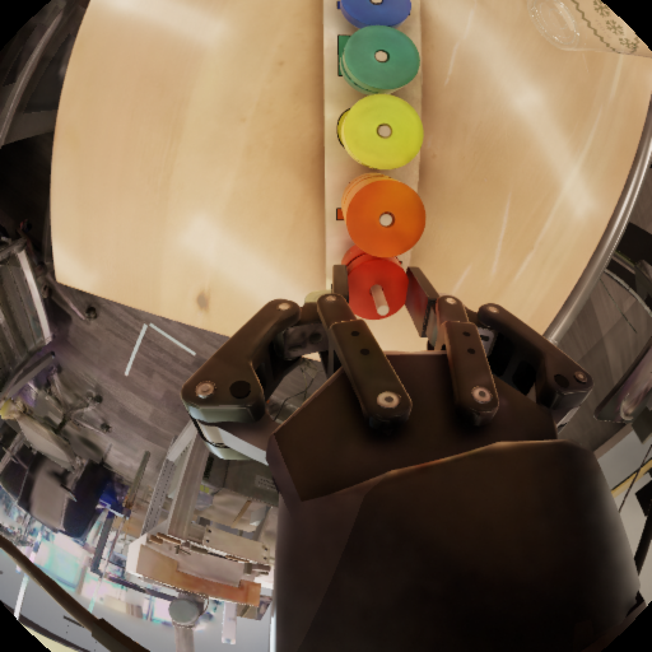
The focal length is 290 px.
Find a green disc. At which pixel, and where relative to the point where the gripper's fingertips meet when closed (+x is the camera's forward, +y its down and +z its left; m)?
(380, 77), offset (-0.059, -0.091, 0.002)

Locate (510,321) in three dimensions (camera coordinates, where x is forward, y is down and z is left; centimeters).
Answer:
(10.2, -0.2, -7.4)

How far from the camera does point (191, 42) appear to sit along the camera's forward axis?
0.103 meters

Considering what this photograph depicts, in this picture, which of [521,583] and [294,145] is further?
[294,145]

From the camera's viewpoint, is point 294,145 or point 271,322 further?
point 294,145

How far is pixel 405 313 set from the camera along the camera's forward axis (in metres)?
0.213

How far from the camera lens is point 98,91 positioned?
11.0cm

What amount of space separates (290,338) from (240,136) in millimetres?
126

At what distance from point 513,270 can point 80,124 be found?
341 millimetres

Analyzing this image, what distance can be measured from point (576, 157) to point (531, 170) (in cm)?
4.9

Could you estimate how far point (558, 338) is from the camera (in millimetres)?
253

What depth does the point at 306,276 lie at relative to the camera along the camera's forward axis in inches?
7.72

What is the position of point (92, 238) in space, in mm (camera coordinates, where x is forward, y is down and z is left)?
(171, -68, 182)

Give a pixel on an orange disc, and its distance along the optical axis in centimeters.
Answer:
(381,201), 11.8 centimeters

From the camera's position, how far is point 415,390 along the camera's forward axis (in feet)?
0.254

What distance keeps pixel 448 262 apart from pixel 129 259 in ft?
0.768

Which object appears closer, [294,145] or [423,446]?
[423,446]

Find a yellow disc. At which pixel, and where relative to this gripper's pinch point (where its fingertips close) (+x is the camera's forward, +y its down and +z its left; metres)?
(406, 149), offset (-0.047, -0.055, -0.010)

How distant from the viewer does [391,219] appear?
0.123 m

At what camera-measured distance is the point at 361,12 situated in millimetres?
86
